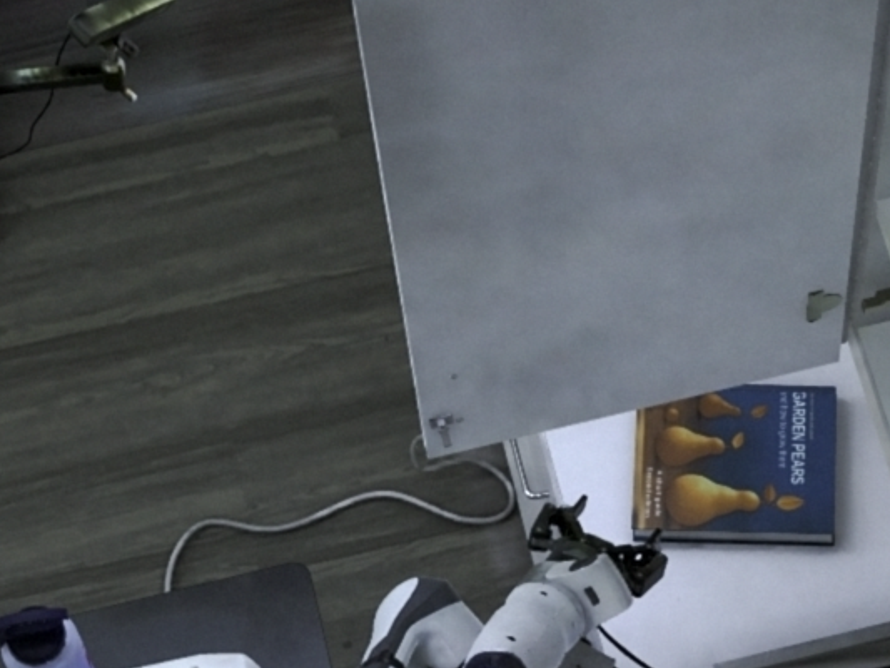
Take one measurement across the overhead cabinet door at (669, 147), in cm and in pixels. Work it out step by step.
Real size ≈ 44.1 cm
Edge pixels: (385, 211), (866, 104)
Size in the image = √((866 - 385)² + (211 - 104)²) = 493 px
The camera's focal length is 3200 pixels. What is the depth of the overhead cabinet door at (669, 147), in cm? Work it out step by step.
Depth = focal length × real size / size in the image = 3200 × 44.1 / 493 = 286.2 cm
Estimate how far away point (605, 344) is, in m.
3.166
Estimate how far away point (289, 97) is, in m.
5.062
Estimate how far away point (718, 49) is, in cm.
272.0
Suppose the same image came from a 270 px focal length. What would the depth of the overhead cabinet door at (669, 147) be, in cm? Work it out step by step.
Depth = focal length × real size / size in the image = 270 × 44.1 / 493 = 24.2 cm
